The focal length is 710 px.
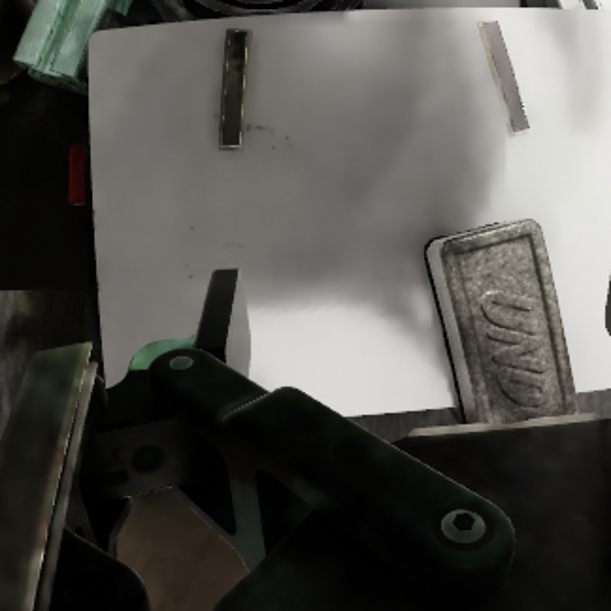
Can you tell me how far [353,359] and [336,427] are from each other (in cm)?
24.9

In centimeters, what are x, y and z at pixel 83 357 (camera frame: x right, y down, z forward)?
(-3.6, 0.9, 11.0)

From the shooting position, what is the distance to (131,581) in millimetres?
73

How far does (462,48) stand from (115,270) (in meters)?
0.204

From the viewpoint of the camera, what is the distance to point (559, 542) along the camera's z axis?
3.05 inches

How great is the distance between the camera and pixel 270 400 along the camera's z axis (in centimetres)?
9.6

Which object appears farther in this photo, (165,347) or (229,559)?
(229,559)

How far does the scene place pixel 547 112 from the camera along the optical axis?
333 millimetres

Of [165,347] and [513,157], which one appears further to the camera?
[513,157]

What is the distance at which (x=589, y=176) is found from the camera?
336 millimetres

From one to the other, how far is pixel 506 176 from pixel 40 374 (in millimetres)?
279

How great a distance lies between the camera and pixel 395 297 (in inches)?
13.27

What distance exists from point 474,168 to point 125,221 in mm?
172

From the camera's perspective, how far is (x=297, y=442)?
0.088 metres

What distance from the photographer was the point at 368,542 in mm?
77

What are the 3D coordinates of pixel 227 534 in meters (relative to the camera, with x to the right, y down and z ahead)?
(-0.012, 0.037, 0.110)

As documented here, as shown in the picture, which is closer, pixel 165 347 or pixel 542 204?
pixel 165 347
